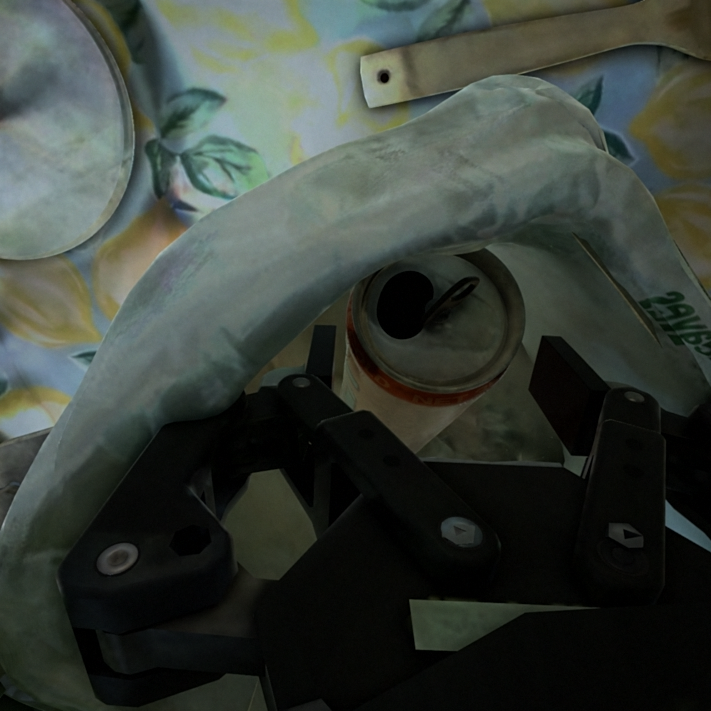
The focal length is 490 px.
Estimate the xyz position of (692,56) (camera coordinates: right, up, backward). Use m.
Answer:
(0.195, 0.172, -0.283)

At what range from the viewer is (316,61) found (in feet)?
0.92

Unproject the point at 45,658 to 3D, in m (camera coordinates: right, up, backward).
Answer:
(-0.069, -0.068, -0.110)

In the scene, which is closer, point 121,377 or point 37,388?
point 121,377

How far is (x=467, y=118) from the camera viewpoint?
10.9 cm

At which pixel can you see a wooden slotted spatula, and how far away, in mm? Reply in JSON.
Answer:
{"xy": [526, 40], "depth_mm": 272}

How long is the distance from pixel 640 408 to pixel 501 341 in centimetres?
4.6

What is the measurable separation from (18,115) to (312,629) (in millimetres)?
313

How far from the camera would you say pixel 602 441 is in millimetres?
98

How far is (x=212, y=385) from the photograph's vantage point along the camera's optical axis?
3.92 inches

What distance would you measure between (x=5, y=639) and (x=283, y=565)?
0.270 ft

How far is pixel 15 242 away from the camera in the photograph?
0.940 feet

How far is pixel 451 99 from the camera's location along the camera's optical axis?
0.12 metres

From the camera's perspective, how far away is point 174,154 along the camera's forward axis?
294 mm

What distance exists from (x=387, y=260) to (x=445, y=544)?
0.06m

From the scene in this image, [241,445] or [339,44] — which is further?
[339,44]

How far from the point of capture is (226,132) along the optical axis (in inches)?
11.47

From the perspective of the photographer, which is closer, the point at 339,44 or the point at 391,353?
the point at 391,353
